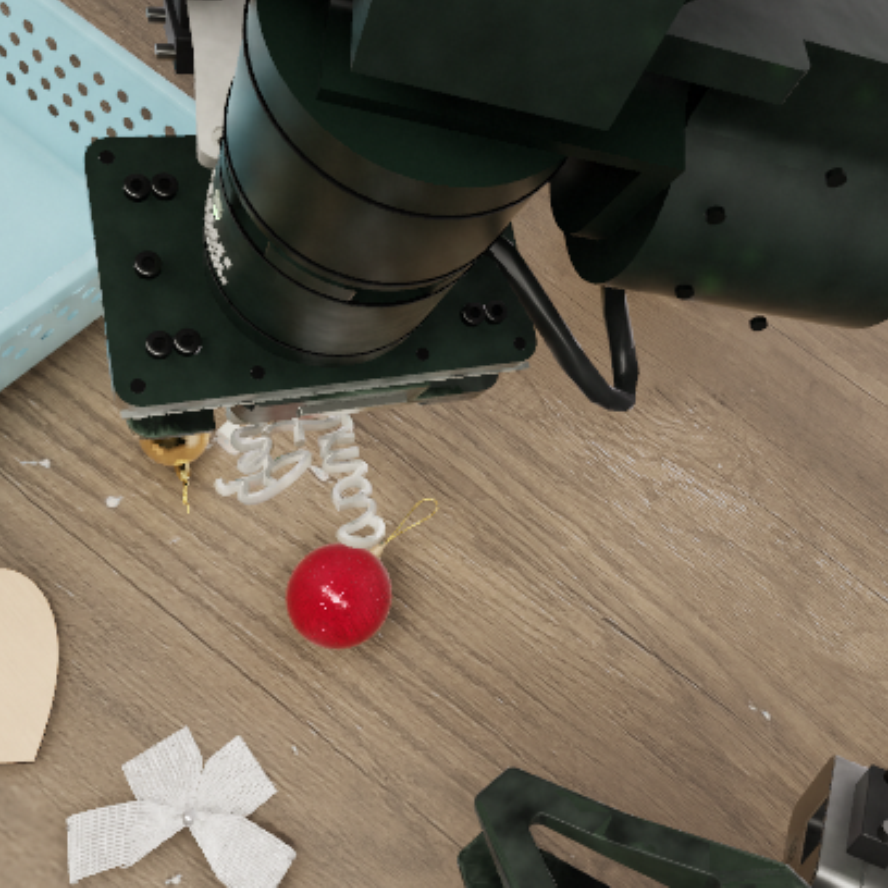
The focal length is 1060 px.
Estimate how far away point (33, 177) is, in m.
0.532
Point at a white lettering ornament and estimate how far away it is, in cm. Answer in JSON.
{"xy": [260, 455], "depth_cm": 32.3}
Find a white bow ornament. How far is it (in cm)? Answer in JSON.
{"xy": [173, 762], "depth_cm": 41.0}
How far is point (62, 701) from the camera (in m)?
0.410
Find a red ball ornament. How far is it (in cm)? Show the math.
Location: (347, 606)
Endpoints: (289, 579), (391, 591)
Apparent span = √((391 − 289)² + (591 − 579)²) = 103 px
Physical span ≈ 4.2 cm
Depth = focal length × physical span / apparent span = 1060 × 4.2 / 103 = 43.2 cm
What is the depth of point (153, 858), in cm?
39.2
